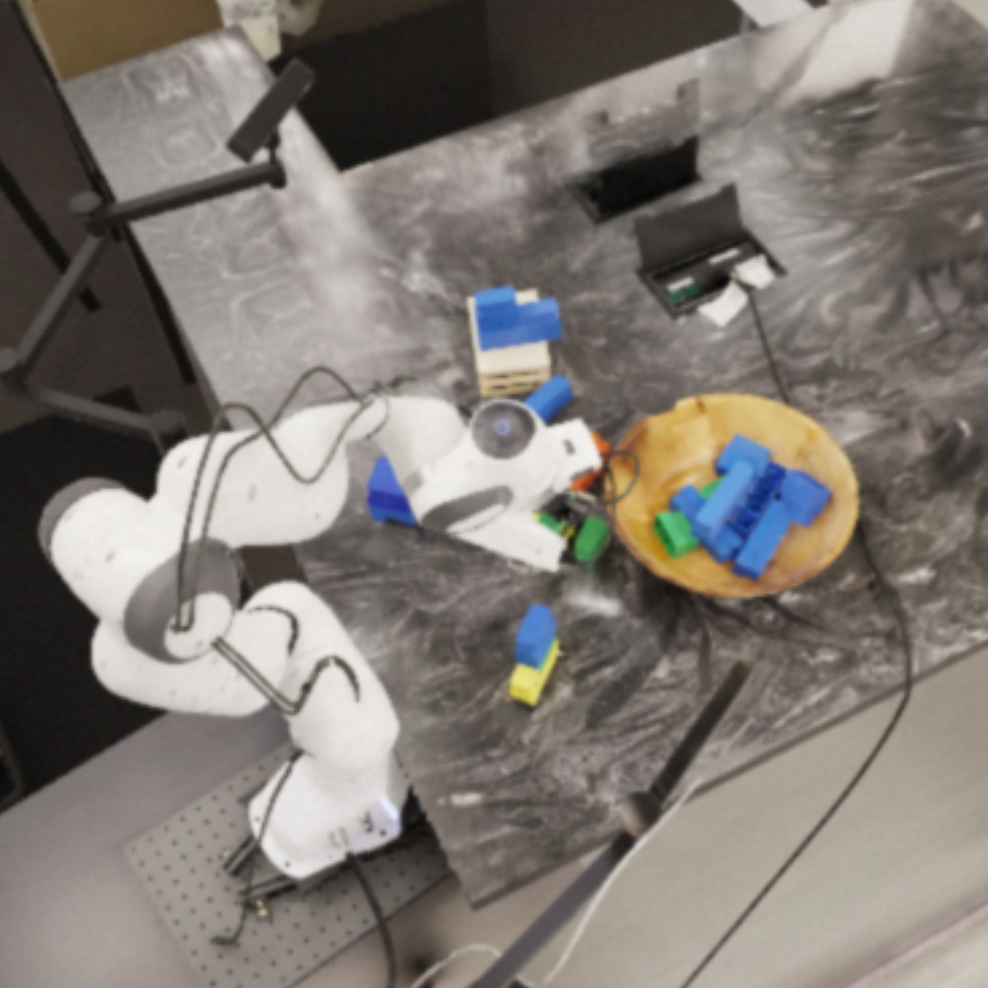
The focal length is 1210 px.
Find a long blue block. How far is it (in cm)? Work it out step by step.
Pixel: (719, 514)
Opposite edges: (696, 538), (750, 465)
Span in the image = √((750 − 696)² + (538 − 465)²) = 91 px
Real span ≈ 13.5 cm
Depth = focal length × real span ÷ span in the image = 1210 × 13.5 ÷ 91 = 179.5 cm
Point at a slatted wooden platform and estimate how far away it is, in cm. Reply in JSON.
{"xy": [525, 363], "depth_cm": 185.0}
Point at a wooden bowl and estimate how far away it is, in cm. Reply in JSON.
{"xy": [670, 441], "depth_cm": 178.1}
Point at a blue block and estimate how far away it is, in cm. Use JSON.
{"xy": [781, 522], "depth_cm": 171.8}
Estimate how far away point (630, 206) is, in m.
2.114
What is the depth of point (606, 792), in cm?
154.6
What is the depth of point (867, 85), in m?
2.279
